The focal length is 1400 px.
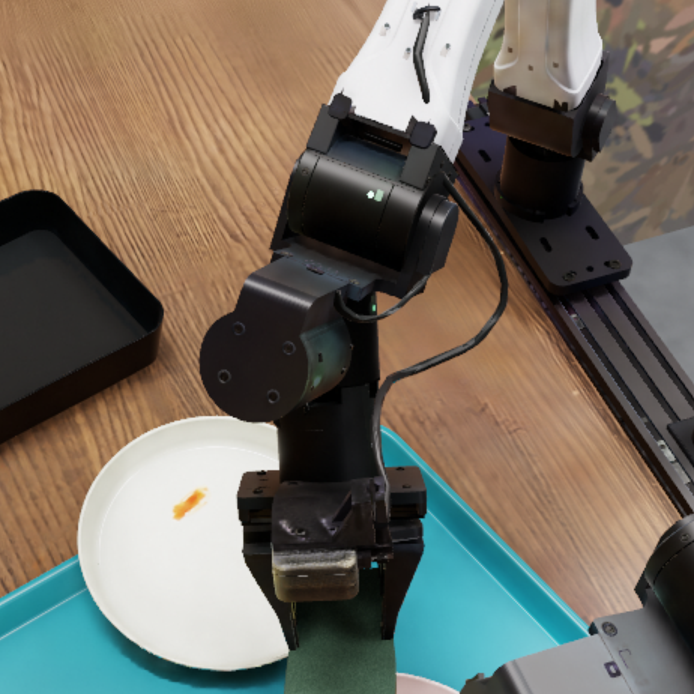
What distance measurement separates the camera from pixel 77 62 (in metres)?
1.281

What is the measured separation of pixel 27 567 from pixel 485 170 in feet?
1.596

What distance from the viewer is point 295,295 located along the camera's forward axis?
0.661 metres

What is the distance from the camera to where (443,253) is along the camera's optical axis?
0.735 metres

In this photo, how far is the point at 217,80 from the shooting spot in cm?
127.1

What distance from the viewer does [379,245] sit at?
71.6cm

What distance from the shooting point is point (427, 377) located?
1.042 meters

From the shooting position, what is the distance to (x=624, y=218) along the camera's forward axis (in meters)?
2.171

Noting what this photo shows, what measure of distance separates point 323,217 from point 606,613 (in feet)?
1.166

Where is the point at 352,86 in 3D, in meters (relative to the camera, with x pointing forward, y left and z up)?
(0.719, -0.002, 0.131)

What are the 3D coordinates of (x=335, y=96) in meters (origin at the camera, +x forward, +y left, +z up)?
(0.721, 0.006, 0.126)

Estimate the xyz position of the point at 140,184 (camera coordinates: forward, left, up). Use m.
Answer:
(1.174, 0.172, 0.135)

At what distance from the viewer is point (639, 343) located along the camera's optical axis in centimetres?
105.2

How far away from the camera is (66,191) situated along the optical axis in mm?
1164
